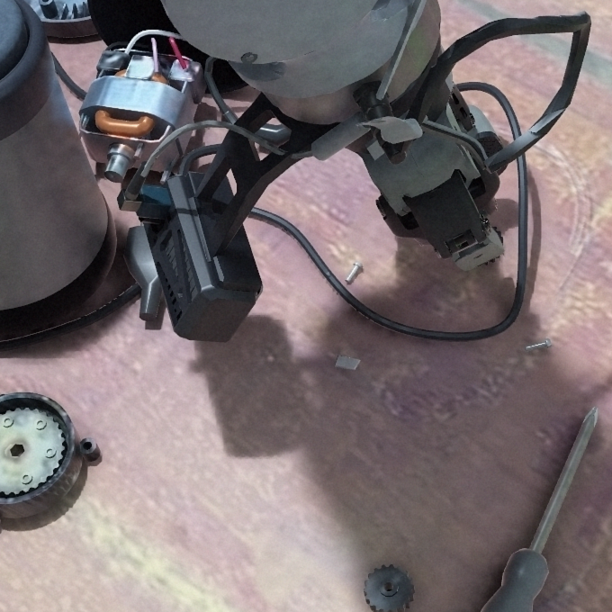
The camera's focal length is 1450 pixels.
(1) Is the camera more than 9.5 inches away from the spot at column 487, row 166?
Solution: yep
(2) is the bare electric motor at column 114, row 106 nearer to camera compared to the grey screwdriver at column 518, row 591
Solution: nope
(3) distance from camera to the spot at column 429, row 387? Measure in inches.
Solution: 25.9 inches
(4) Which has the lower depth value, the spot at column 526, row 591 or the spot at column 203, row 60?
Solution: the spot at column 526, row 591
(5) Could you check if the black gearbox at column 3, row 475 is closer to the camera than 61 inches?
Solution: yep
(6) What distance separates the spot at column 454, row 591 from the camera? Measure in inches.
Solution: 23.9 inches
